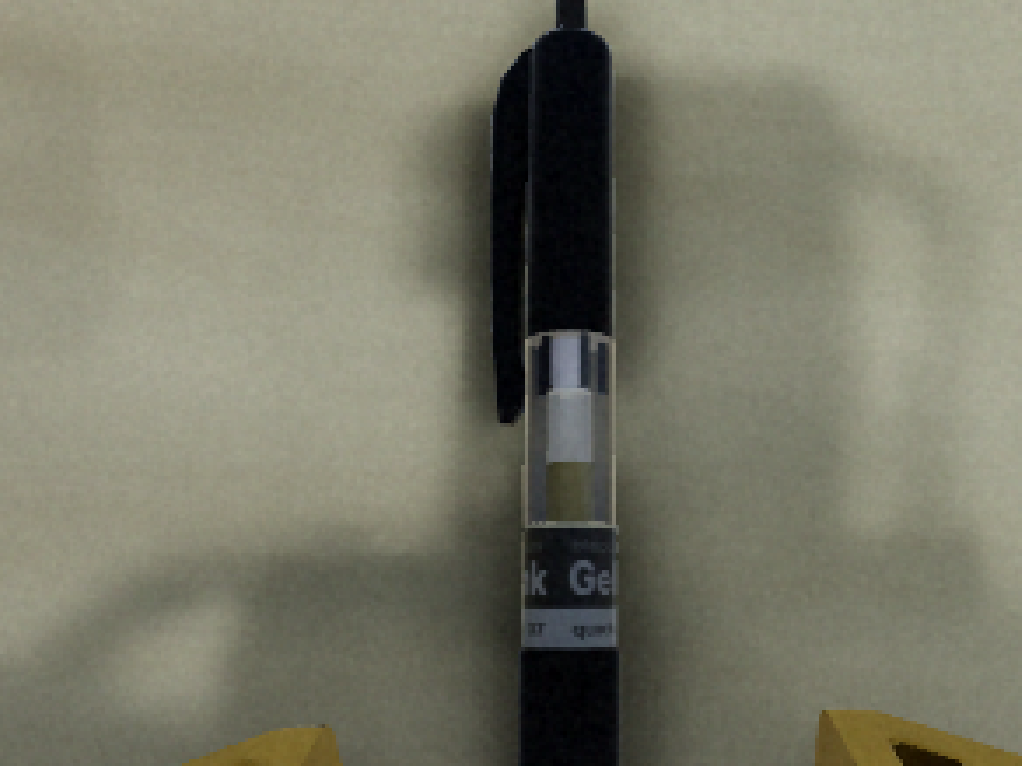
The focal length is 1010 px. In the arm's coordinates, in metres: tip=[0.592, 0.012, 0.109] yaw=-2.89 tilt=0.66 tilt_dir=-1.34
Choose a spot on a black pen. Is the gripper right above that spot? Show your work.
Black pen: pixel (572, 501)
Spot straight below the gripper: (579, 716)
Error right in the image: about -0.001 m
Error up in the image: about 0.026 m
Image right, in the arm's axes = (cos(yaw), sin(yaw)) = (cos(-2.89), sin(-2.89)) = (-0.969, -0.249)
Image up, in the arm's axes = (-sin(yaw), cos(yaw)) = (0.249, -0.969)
Move = error right * image right + error up * image up = -0.001 * (-0.969, -0.249) + 0.026 * (0.249, -0.969) = (0.007, -0.025) m
New position = tip + move = (0.592, 0.012) + (0.007, -0.025) = (0.599, -0.013) m
Distance to move = sqrt(0.007^2 + (-0.025)^2) = 0.026 m
Lined up (within 0.02 m)? 0.026 >= 0.02, so no
